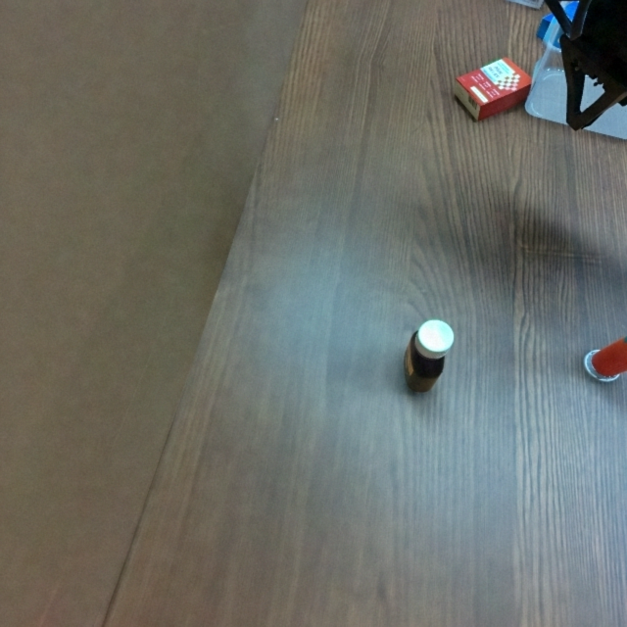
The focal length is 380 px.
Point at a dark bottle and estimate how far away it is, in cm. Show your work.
Position in the image: (414, 364)
Edges: (405, 351), (436, 381)
Span in the image = sqrt((436 - 405)^2 + (381 - 351)^2) = 43 px
Physical span ≈ 4.5 cm
Distance = focal length * physical span / span in the image = 380 * 4.5 / 43 = 39.8 cm
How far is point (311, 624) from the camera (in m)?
0.346
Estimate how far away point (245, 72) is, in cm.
50.5
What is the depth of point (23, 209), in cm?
22.9
